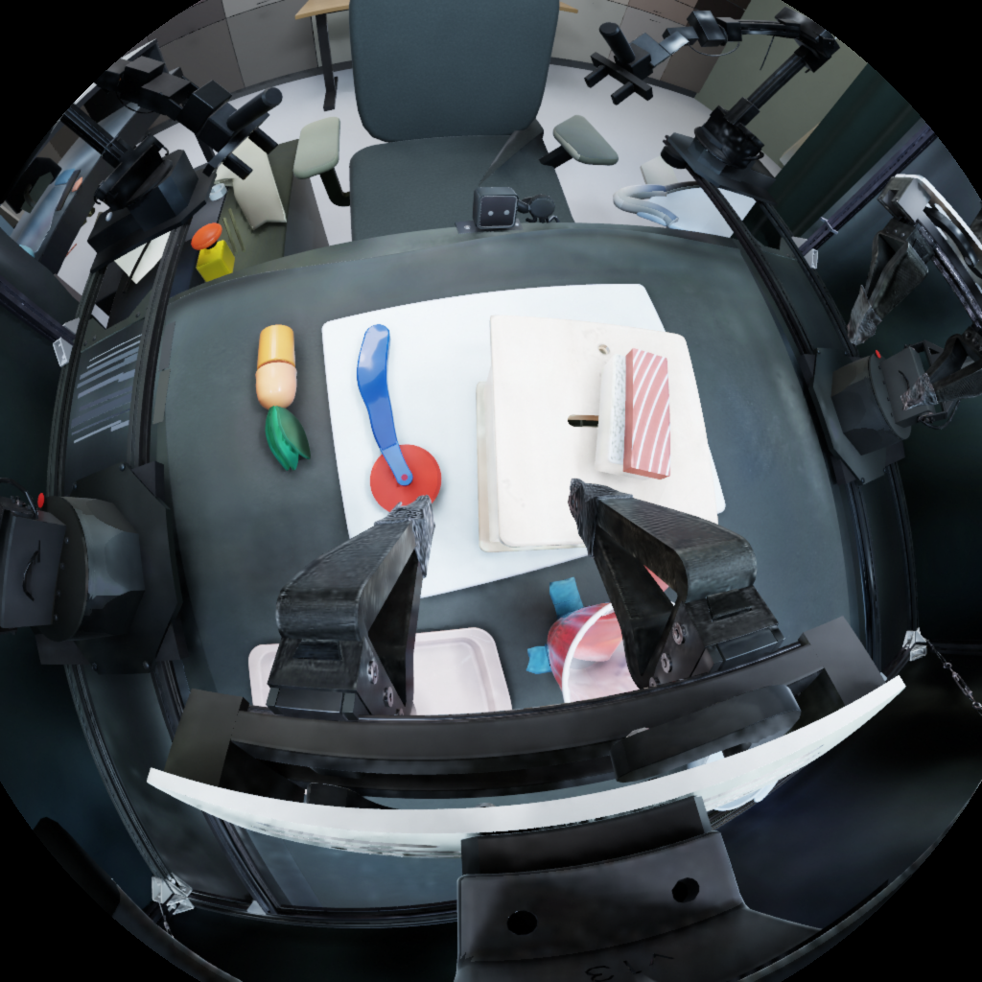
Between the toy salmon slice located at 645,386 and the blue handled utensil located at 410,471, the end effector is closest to the toy salmon slice.
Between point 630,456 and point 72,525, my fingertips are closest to point 630,456.
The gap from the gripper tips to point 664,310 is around 38.9 cm.
